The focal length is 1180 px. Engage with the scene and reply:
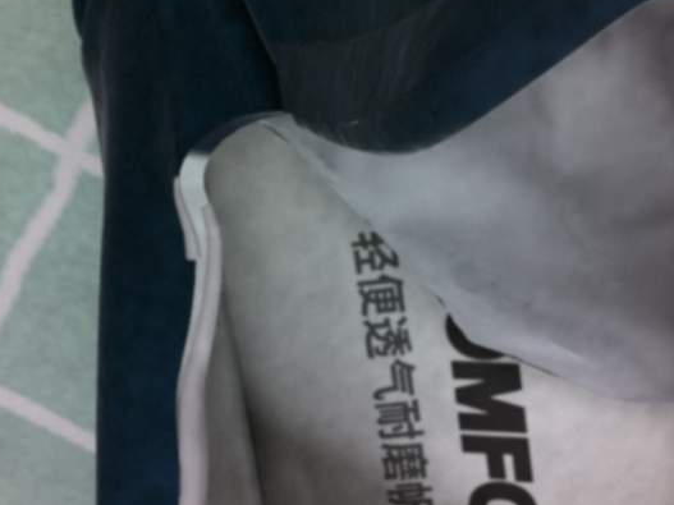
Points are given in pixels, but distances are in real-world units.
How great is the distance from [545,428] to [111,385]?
5.7 centimetres

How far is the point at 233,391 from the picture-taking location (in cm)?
13.2

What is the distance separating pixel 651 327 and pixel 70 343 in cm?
9.2

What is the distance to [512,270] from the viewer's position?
11.4 cm

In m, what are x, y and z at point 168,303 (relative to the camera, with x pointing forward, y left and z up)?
(0.093, 0.013, -0.004)

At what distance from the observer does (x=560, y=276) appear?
113 mm

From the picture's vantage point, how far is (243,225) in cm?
13.2

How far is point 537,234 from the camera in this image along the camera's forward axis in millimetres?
109

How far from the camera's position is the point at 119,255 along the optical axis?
0.096 m

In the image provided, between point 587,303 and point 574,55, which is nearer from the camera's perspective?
point 574,55

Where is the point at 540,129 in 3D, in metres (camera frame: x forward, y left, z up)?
(0.098, -0.017, 0.010)

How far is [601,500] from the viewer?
136 millimetres

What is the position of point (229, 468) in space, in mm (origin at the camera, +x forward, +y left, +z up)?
(128, 12, -23)

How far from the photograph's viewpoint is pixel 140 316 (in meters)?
0.095

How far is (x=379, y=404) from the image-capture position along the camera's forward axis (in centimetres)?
13.5

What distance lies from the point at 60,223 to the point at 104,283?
0.257 feet

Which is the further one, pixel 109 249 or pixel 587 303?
pixel 587 303

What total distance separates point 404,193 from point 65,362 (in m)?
0.088

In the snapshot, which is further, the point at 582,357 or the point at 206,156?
the point at 582,357

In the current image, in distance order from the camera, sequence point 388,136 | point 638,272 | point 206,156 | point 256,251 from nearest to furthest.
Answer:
point 388,136 < point 206,156 < point 638,272 < point 256,251

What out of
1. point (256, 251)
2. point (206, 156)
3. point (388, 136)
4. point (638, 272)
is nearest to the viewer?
point (388, 136)

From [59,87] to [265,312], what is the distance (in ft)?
0.183
